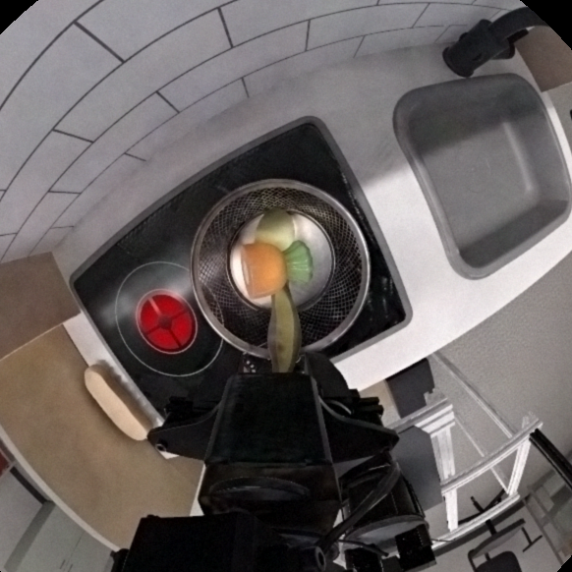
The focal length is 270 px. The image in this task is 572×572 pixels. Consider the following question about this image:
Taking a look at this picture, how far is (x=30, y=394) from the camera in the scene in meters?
0.14

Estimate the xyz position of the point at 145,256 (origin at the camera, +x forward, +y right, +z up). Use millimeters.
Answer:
(201, -117, 26)

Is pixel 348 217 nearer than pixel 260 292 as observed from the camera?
Yes

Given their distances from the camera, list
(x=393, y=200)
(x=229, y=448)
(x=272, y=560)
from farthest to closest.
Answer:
1. (x=393, y=200)
2. (x=229, y=448)
3. (x=272, y=560)

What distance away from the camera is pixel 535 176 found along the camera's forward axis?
0.23 meters

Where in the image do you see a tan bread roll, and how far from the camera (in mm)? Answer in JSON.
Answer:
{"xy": [129, 423], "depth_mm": 218}

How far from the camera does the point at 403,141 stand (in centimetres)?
17.9

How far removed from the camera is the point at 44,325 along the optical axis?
6.47 inches

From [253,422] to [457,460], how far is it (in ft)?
6.10

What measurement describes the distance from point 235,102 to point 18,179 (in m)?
0.16

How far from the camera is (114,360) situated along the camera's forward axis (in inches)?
8.78

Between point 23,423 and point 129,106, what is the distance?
10.01 inches

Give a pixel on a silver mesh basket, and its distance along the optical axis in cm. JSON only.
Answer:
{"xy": [307, 294], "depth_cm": 20.7}

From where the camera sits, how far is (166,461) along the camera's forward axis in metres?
0.26

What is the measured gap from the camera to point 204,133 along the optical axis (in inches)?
7.21

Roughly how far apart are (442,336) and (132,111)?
12.00 inches

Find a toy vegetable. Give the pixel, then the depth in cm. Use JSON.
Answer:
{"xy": [271, 261], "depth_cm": 16.3}

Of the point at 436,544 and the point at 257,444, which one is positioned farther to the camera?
the point at 436,544

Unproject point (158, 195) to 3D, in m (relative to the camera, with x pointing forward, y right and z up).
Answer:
(0.194, -0.104, 0.076)

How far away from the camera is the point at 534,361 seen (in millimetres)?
1010
